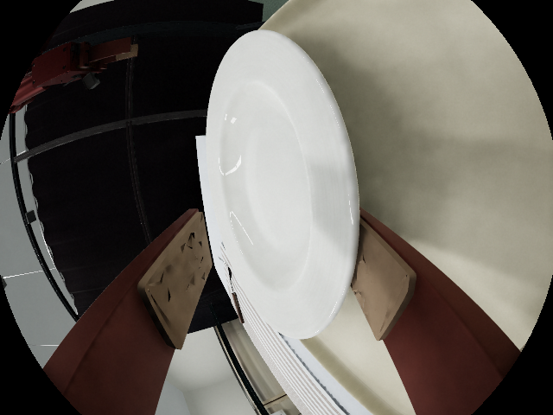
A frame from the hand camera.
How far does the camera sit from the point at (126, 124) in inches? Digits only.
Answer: 31.6
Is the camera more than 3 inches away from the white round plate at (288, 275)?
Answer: Yes.
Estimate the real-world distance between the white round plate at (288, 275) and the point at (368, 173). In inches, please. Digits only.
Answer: 3.5
